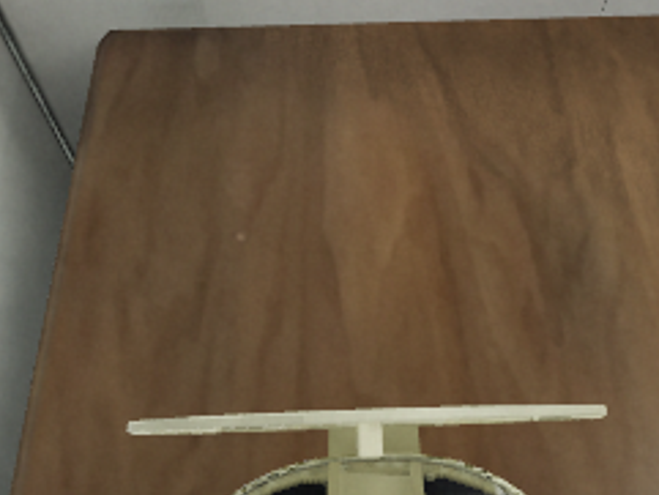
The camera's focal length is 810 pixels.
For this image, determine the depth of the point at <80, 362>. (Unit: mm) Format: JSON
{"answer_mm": 413}
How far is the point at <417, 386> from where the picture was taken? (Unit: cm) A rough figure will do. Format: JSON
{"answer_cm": 39}
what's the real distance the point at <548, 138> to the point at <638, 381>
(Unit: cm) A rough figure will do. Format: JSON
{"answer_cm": 16}
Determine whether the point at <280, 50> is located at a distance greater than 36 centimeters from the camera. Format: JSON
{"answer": true}
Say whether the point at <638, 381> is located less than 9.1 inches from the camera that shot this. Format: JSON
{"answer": false}
